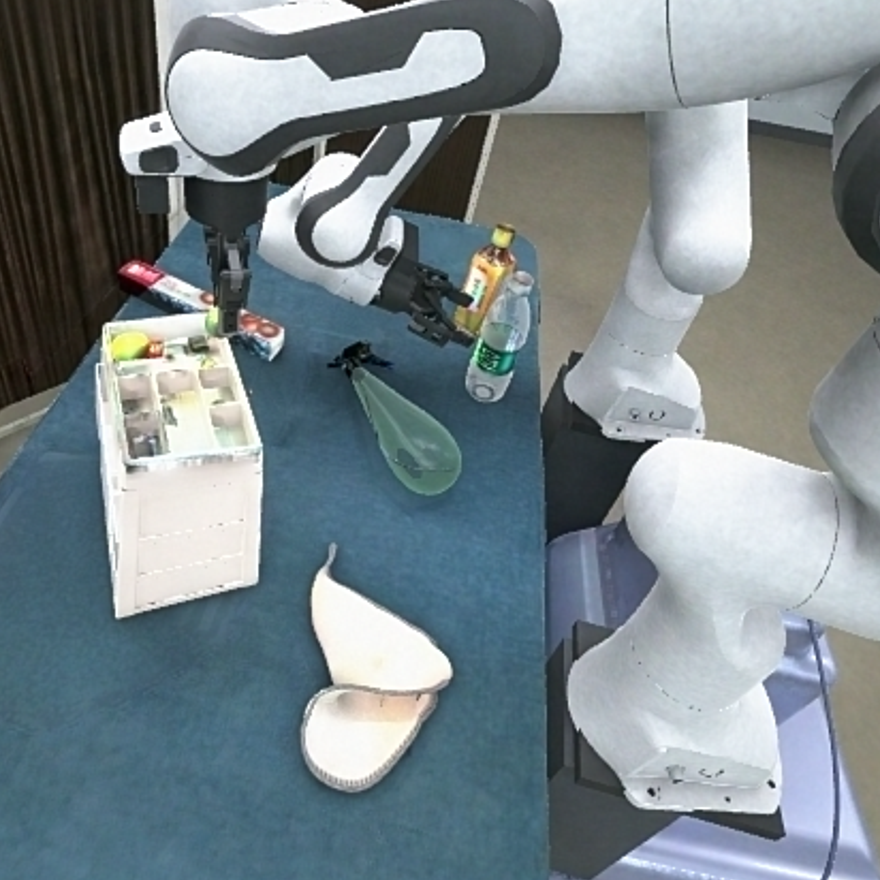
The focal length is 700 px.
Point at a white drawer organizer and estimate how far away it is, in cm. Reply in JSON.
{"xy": [197, 421], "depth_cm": 72.2}
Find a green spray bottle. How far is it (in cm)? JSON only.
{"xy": [411, 428], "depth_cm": 92.7}
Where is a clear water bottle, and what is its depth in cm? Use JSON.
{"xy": [505, 312], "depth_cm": 98.9}
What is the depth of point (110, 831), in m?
0.629
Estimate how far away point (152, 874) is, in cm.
61.0
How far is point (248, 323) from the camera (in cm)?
111.2
